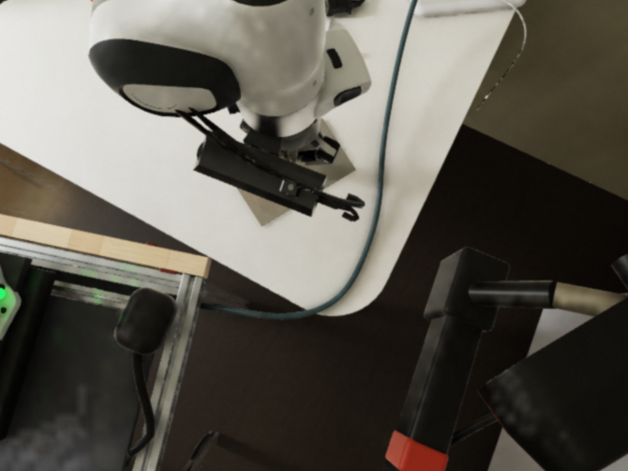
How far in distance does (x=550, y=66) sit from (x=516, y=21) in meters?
0.160

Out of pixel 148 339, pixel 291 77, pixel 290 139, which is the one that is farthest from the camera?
pixel 148 339

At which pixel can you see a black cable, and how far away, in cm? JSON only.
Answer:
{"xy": [148, 428], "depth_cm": 52.6}

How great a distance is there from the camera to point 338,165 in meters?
0.633

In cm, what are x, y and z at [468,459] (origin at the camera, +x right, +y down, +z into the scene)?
(45.7, 66.5, 125.9)

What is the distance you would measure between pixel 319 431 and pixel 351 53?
3.709ft

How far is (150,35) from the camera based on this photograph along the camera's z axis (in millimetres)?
282

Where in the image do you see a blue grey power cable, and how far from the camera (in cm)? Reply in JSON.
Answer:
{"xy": [373, 229], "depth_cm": 60.7}

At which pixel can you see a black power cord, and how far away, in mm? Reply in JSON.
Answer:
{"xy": [349, 4], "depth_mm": 669}

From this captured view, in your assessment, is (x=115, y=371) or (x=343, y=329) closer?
(x=115, y=371)

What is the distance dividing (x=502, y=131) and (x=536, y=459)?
4.772ft

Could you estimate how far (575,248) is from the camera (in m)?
1.407

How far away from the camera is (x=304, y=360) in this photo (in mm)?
1285

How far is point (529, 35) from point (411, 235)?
622mm

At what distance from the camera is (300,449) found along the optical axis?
4.051 feet

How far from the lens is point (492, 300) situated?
8.46 inches

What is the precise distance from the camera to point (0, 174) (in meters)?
1.341

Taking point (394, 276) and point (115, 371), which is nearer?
point (115, 371)

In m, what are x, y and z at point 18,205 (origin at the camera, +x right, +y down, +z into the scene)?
(-0.954, -0.098, 1.325)

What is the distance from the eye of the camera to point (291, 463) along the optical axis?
1226 mm
